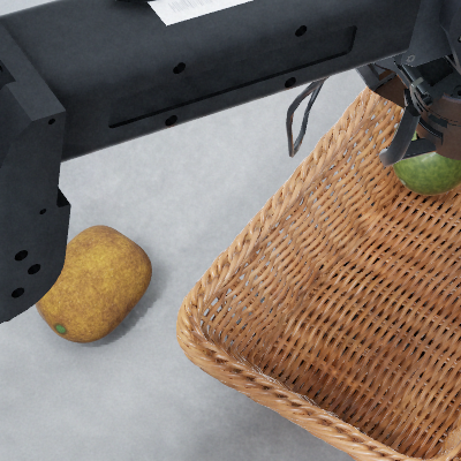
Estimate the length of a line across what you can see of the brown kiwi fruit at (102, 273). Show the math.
True span ≈ 7.2 cm
Endpoints: (67, 340), (123, 235)
Apparent span = √((123 − 67)² + (340 − 235)²) = 119 px
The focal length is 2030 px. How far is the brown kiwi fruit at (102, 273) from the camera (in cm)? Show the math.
Depth = focal length × true span ÷ apparent span = 2030 × 7.2 ÷ 119 = 122.8 cm
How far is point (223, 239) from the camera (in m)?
1.283
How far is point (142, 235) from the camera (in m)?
1.286
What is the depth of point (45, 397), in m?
1.219
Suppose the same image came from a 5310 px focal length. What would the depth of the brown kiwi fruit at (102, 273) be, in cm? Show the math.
Depth = focal length × true span ÷ apparent span = 5310 × 7.2 ÷ 119 = 321.3 cm
